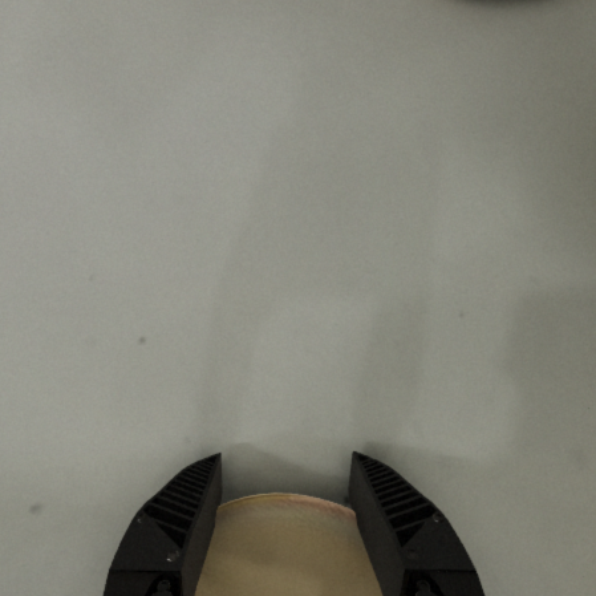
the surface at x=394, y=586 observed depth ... 9.6 cm
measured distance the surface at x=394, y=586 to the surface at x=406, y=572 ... 1.3 cm
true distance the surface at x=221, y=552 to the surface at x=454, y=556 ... 9.5 cm
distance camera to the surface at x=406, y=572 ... 9.0 cm
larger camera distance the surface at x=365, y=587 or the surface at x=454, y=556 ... The surface at x=365, y=587
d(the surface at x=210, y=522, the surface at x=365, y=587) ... 7.4 cm
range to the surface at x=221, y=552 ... 12.7 cm
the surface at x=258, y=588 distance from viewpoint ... 12.3 cm
